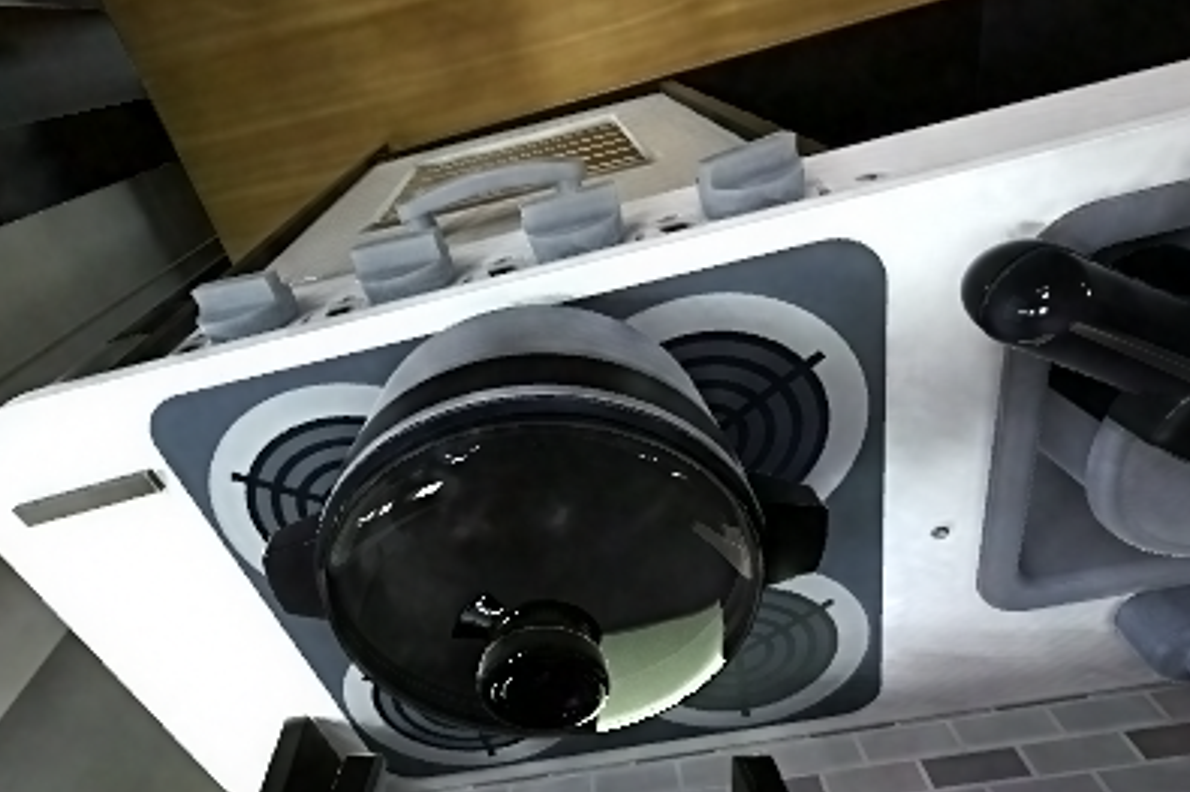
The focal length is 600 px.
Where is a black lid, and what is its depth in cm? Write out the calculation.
Pixel: (549, 549)
Endpoints: (314, 566), (767, 566)
Apparent span = 767 − 314 = 453 px
Real span ≈ 11.1 cm
Depth = focal length × real span ÷ apparent span = 600 × 11.1 ÷ 453 = 14.7 cm
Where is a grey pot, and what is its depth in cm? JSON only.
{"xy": [408, 399], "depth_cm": 15.2}
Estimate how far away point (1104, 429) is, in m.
0.192
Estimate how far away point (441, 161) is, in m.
0.546
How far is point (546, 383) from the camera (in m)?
0.140
